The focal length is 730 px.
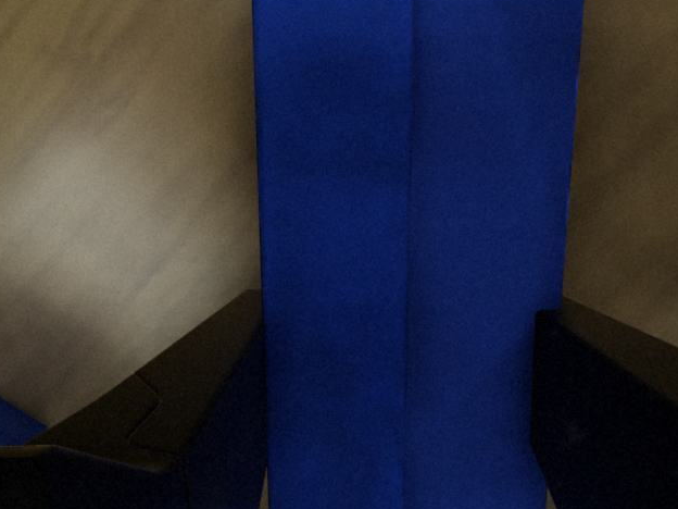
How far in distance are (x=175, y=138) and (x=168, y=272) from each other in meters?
0.026

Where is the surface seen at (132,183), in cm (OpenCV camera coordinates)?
(-3.9, -1.3, 13.8)

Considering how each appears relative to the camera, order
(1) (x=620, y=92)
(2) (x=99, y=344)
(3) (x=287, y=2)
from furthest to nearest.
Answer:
(2) (x=99, y=344) → (1) (x=620, y=92) → (3) (x=287, y=2)

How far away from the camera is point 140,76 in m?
0.132

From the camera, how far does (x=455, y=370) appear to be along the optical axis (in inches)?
3.84

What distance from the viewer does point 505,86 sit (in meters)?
0.089

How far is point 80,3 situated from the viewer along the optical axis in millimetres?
130

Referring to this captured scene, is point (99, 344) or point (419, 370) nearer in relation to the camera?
point (419, 370)

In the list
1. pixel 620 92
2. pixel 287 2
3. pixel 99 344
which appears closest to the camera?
pixel 287 2

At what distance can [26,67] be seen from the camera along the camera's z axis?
134 mm

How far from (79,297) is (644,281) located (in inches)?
4.25

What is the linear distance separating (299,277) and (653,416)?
0.142ft

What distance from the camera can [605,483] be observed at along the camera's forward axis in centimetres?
8.1

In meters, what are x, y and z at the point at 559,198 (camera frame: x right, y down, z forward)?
(0.028, -0.007, 0.092)

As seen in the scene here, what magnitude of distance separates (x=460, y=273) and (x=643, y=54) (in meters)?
0.058

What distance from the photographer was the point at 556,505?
0.094m

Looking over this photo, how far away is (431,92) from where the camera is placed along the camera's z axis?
0.088 m

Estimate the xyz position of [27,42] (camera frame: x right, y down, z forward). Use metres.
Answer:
(-0.057, -0.038, 0.132)

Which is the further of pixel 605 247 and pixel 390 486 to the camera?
pixel 605 247

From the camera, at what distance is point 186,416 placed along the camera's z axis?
2.62 inches

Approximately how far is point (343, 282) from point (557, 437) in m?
0.033

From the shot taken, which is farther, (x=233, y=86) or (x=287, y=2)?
(x=233, y=86)
